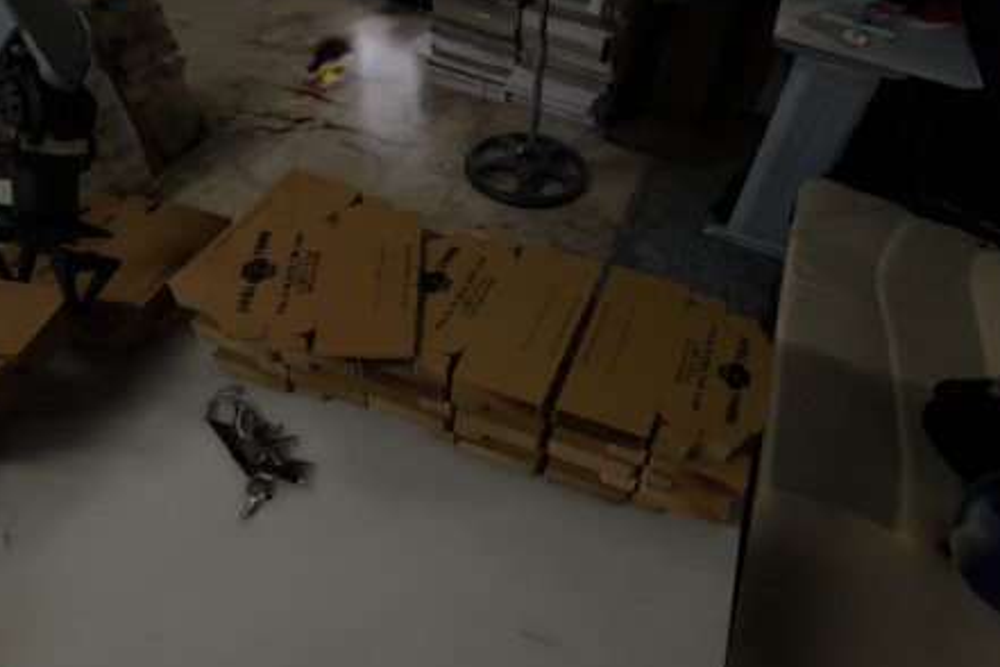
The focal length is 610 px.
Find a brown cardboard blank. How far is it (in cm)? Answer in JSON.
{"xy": [268, 268], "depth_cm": 70.3}
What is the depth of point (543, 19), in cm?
203.4
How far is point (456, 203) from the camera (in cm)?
228.4
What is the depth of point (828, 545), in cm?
112.2
